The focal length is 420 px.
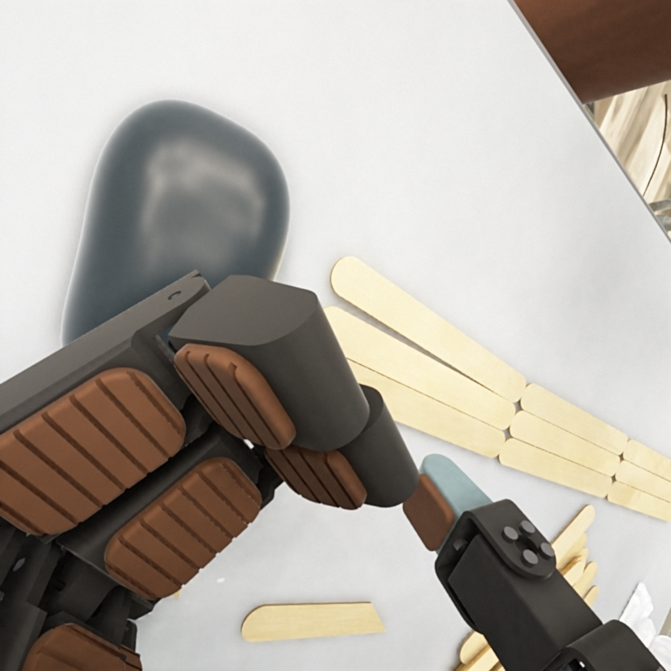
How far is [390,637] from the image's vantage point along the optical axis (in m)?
0.238

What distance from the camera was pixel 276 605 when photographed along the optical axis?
0.628 ft

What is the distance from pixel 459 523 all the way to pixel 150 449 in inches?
3.80

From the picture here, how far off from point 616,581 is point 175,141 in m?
0.485

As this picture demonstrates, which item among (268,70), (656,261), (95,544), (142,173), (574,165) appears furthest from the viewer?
(656,261)

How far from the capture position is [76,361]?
6.1 centimetres

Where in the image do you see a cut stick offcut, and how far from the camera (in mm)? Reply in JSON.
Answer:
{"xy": [273, 627], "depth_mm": 193}

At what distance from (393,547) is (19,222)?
0.218 m

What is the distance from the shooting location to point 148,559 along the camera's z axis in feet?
0.234

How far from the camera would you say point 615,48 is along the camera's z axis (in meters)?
0.411

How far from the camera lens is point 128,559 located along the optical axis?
0.068 m

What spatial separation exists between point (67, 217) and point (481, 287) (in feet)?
0.604

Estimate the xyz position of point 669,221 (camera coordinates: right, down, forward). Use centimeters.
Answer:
(71.0, -24.2, 88.6)

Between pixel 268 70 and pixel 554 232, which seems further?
pixel 554 232

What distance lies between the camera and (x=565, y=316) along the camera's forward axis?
0.260 metres

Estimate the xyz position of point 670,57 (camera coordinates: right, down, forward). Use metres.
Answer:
(0.316, -0.262, 0.393)

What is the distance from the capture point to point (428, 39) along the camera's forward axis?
0.574 feet

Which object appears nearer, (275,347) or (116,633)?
(275,347)
